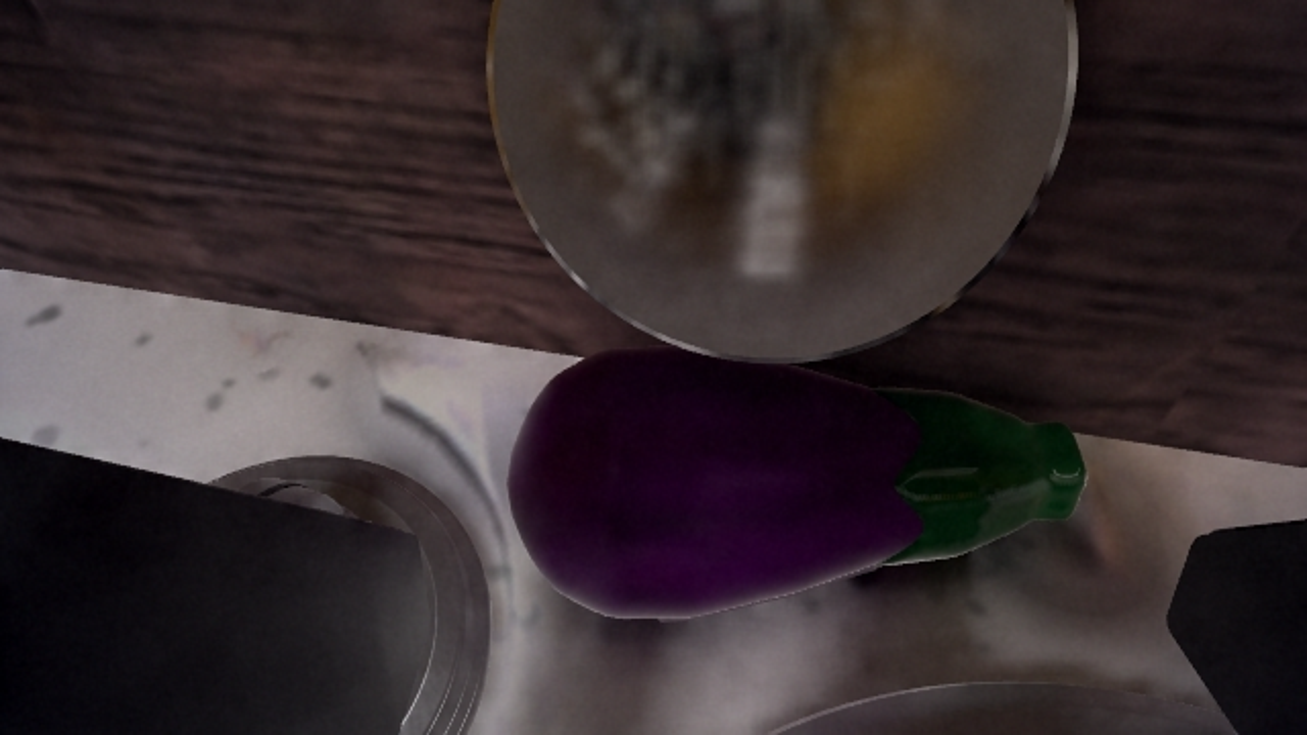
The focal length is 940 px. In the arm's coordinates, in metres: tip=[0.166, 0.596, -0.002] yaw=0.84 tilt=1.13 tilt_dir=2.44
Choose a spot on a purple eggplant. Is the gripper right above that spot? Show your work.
Purple eggplant: pixel (642, 460)
Spot straight below the gripper: (786, 666)
Error right in the image ≈ -0.016 m
Error up in the image ≈ 0.011 m
Image right, in the arm's axes = (cos(yaw), sin(yaw)) = (cos(0.84), sin(0.84)) = (0.667, 0.745)
Image up, in the arm's axes = (-sin(yaw), cos(yaw)) = (-0.745, 0.667)
Move = error right × image right + error up × image up = -0.016 × (0.667, 0.745) + 0.011 × (-0.745, 0.667) = (-0.019, -0.005) m
New position = tip + move = (0.166, 0.596) + (-0.019, -0.005) = (0.147, 0.591) m
Distance to move = √((-0.019)² + (-0.005)²) = 0.01965 m
Lined up (within 0.02 m)? 0.01965 < 0.02, so yes
